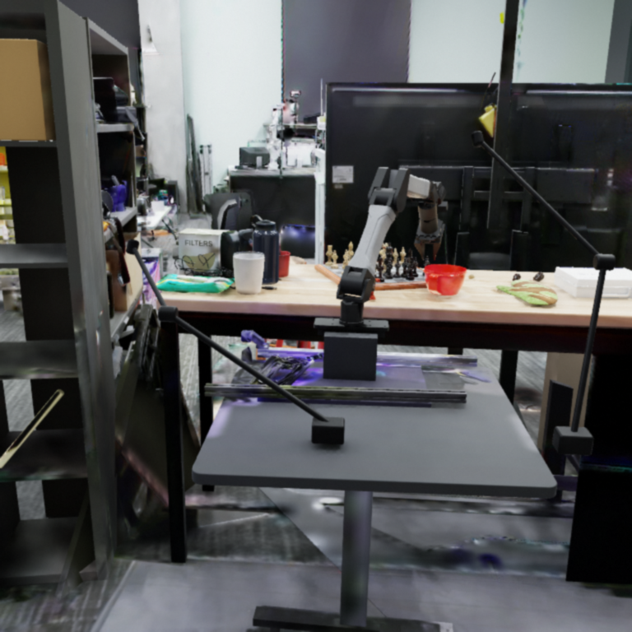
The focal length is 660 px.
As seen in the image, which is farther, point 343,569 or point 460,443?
point 343,569

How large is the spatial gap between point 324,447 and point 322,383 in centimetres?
34.0

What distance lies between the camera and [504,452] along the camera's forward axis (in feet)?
4.656

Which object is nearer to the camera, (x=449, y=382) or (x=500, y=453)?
(x=500, y=453)

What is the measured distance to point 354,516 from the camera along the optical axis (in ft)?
6.190

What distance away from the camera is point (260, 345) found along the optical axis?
1.909 metres

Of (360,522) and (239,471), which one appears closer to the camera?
(239,471)

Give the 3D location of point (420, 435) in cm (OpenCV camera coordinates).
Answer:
(23.5, 26.8, 148.8)

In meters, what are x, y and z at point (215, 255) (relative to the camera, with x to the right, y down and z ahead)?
(-0.354, -0.213, 2.335)

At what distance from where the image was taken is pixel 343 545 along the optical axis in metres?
1.918

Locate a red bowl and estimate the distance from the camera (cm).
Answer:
(453,276), 214.1 cm

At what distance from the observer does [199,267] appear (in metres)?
2.353

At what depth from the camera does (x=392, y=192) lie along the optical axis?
1.819 metres

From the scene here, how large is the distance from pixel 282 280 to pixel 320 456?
1056 mm

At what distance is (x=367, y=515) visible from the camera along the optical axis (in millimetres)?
1881

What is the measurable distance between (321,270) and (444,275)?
50.8cm

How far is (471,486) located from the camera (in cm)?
129.0

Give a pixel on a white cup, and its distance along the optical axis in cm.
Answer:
(249, 265), 209.3 cm

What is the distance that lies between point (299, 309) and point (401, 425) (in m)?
0.643
